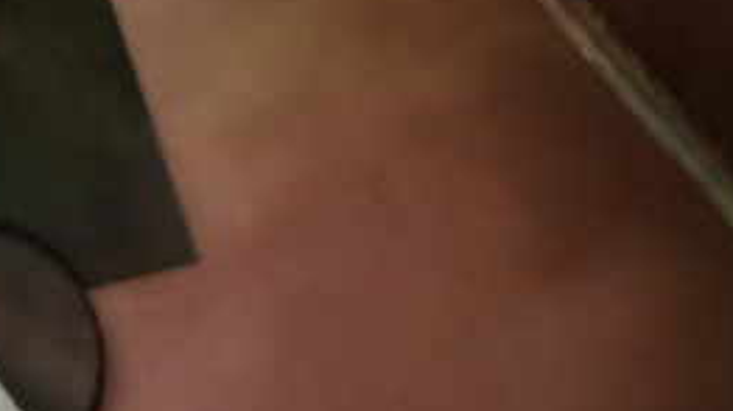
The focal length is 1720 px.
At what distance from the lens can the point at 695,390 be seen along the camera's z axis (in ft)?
6.741

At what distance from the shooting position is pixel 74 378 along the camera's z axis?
1885 millimetres

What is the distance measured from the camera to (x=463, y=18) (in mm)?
2232

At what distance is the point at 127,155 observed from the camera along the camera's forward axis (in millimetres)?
2058

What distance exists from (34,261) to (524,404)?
0.590 m

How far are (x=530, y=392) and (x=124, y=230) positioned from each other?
513 mm

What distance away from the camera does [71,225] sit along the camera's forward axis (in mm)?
2005

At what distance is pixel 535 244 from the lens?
6.903ft

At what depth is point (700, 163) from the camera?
86.02 inches

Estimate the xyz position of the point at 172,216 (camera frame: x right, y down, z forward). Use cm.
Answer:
(-23.1, 1.3, 203.2)

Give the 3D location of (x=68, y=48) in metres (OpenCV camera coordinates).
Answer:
(-0.369, -0.194, 2.108)

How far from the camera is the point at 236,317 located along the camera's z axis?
6.542 feet

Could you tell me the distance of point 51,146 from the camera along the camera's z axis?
204.6 centimetres

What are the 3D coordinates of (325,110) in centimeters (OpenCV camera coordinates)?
(-5.1, -11.8, 213.7)
